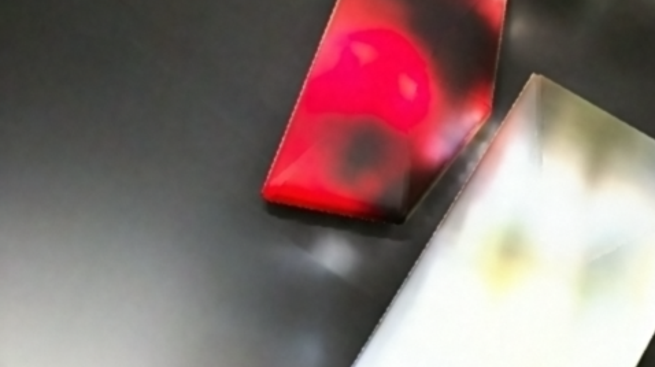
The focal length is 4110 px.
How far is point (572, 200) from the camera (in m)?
0.64
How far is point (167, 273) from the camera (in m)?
0.61
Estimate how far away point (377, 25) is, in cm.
64.7
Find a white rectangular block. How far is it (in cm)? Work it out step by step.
Position in the image: (515, 330)
Edges: (433, 234), (638, 360)
Span in pixels = sqrt((638 - 433)^2 + (360 - 234)^2) = 241 px
True span ≈ 3.7 cm
Depth = focal length * true span / span in pixels = 4110 * 3.7 / 241 = 63.1 cm
